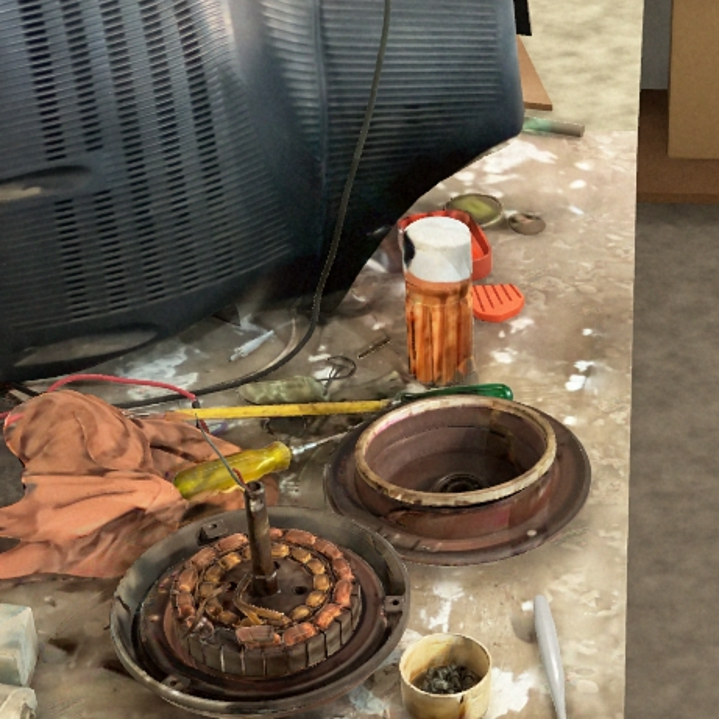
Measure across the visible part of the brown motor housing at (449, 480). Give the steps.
Actual size ≈ 19.7 cm
Edge pixels: (323, 480), (591, 480)
Apparent size = 591 − 323 = 268 px
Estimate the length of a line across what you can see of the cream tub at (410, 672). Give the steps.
Actual size ≈ 5.9 cm
Edge pixels: (399, 676), (491, 676)
Apparent size = 491 − 399 = 92 px
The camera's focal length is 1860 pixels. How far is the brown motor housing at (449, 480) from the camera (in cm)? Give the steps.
Distance from the camera = focal length × actual size ÷ apparent size = 1860 × 19.7 ÷ 268 = 136.7 cm
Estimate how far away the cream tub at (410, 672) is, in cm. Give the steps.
Distance from the camera = focal length × actual size ÷ apparent size = 1860 × 5.9 ÷ 92 = 119.3 cm
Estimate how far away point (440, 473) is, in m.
1.421
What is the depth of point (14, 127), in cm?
137.5
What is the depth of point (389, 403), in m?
1.479
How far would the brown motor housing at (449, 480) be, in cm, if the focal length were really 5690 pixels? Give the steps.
Distance from the camera = focal length × actual size ÷ apparent size = 5690 × 19.7 ÷ 268 = 418.3 cm
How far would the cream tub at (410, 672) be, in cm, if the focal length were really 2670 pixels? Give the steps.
Distance from the camera = focal length × actual size ÷ apparent size = 2670 × 5.9 ÷ 92 = 171.2 cm
